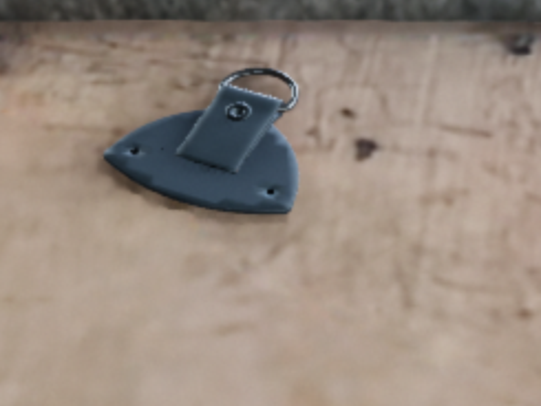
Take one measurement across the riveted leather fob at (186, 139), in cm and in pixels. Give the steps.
True size ~ 4.3 cm
Edges: (121, 138), (289, 141)
Apparent size = sqrt((289 - 121)**2 + (141 - 138)**2) = 168 px
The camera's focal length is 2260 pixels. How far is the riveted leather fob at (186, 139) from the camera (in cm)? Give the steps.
Distance from the camera = focal length * true size / apparent size = 2260 * 4.3 / 168 = 57.8 cm
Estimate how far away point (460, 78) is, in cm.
58.7
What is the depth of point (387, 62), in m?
0.60
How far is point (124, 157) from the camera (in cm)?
57.7
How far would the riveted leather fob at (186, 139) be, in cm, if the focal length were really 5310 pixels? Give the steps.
Distance from the camera = focal length * true size / apparent size = 5310 * 4.3 / 168 = 135.9 cm
